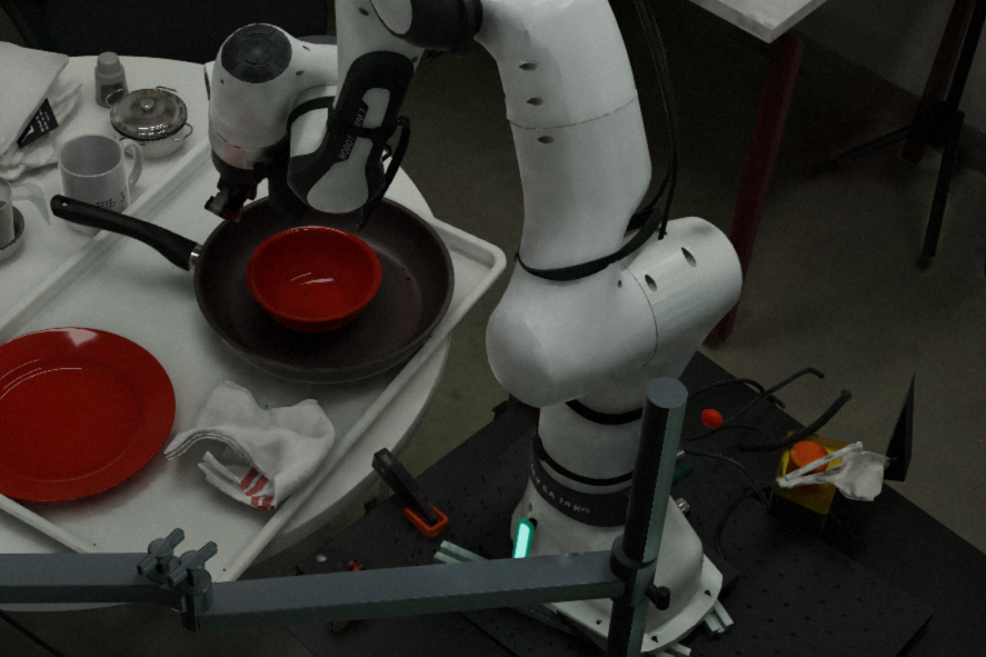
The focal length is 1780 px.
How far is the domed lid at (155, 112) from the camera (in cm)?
230.9
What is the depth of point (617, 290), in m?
1.510
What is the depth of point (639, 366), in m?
1.560
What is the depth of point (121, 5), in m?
2.931
